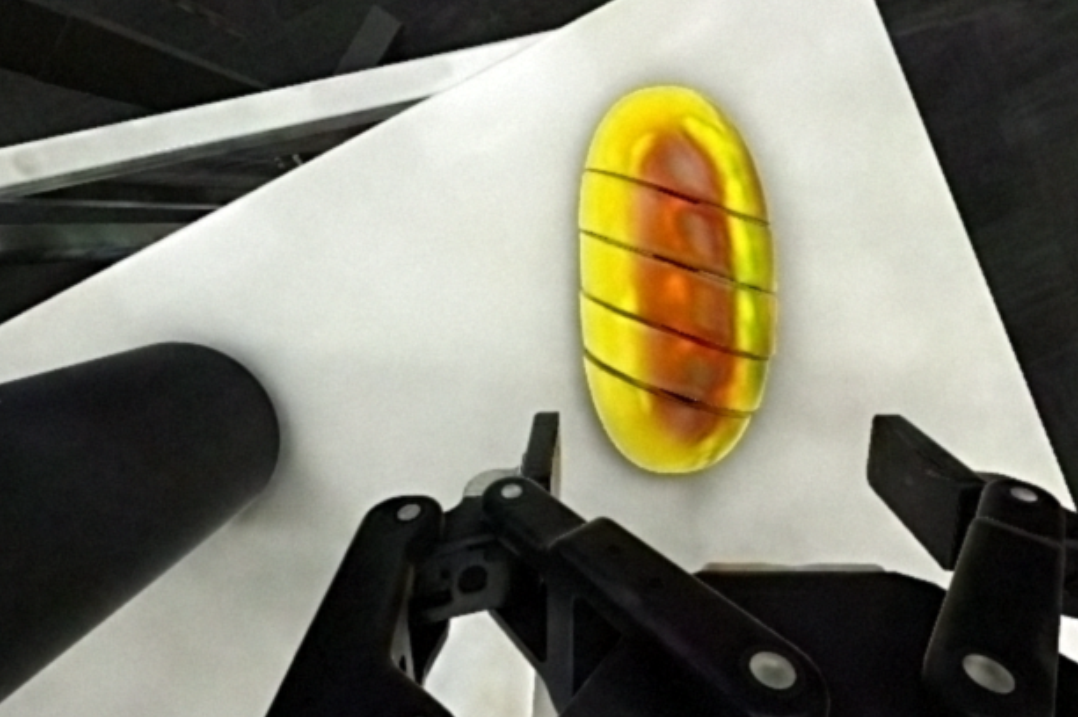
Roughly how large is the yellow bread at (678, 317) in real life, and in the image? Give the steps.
Actual size ≈ 15.0 cm
Opposite edges: (674, 86), (682, 472)
Size in the image = √((682 - 674)² + (472 - 86)²) = 386 px
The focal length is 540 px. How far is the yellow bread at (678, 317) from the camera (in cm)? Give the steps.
Distance from the camera = focal length · actual size / size in the image = 540 · 15.0 / 386 = 21.0 cm
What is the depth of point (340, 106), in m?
0.28
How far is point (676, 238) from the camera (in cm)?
19.4
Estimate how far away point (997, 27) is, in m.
1.21
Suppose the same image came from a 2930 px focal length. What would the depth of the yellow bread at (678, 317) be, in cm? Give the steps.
Distance from the camera = focal length · actual size / size in the image = 2930 · 15.0 / 386 = 113.9 cm
